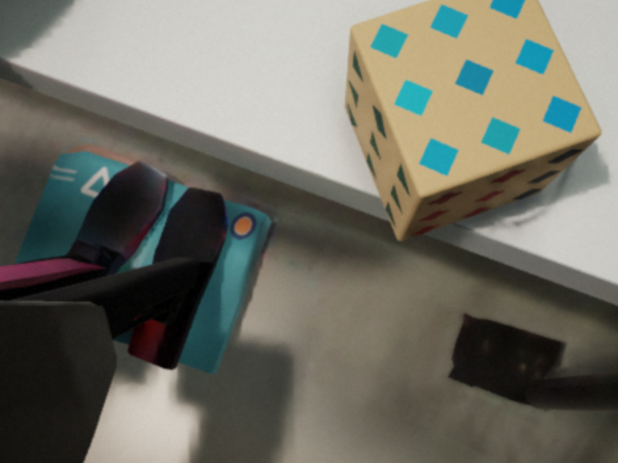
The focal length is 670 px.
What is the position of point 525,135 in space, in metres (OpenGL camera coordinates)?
(0.062, 0.028, -0.191)

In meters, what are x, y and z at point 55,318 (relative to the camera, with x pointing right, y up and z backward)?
(-0.029, -0.010, -0.076)

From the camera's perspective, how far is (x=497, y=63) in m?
0.197

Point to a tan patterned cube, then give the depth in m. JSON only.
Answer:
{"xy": [461, 117], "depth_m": 0.193}

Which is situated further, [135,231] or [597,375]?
[135,231]

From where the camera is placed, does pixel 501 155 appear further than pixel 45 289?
No

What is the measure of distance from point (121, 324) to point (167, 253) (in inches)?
9.66

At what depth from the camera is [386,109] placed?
194 mm

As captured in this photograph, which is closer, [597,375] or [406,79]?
[406,79]

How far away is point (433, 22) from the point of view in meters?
0.200

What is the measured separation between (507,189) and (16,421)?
0.595 feet

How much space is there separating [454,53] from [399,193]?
4.6cm

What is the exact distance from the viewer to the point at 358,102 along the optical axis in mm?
226

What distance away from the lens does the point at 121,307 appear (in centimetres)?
70.3

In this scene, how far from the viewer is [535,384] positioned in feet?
3.007

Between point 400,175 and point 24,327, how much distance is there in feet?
0.477

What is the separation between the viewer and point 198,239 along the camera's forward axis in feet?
3.126

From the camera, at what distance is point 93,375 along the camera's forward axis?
0.089m
